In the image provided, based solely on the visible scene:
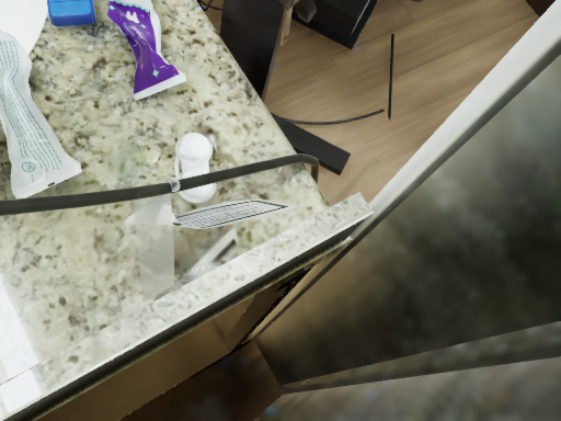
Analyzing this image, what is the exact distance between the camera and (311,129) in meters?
1.452

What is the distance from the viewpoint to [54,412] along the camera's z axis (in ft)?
3.233

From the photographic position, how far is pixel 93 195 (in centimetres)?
29.6

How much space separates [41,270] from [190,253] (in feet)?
0.368

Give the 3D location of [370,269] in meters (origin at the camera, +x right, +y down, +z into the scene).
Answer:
(0.090, 0.058, 0.498)

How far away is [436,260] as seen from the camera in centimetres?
39.3

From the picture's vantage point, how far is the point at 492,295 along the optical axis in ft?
1.156

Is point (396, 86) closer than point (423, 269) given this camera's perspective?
No

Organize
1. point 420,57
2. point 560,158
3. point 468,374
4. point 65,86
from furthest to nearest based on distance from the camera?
1. point 420,57
2. point 65,86
3. point 468,374
4. point 560,158

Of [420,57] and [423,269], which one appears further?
[420,57]

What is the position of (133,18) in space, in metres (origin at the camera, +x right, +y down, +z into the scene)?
(-0.134, -0.175, 0.457)

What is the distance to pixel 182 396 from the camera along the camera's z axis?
113.4 cm

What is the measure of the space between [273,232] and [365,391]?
0.928 feet

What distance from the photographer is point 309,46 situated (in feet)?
5.119

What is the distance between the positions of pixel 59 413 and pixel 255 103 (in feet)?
2.711

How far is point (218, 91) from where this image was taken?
0.468 meters

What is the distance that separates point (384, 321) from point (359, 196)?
20.8 cm
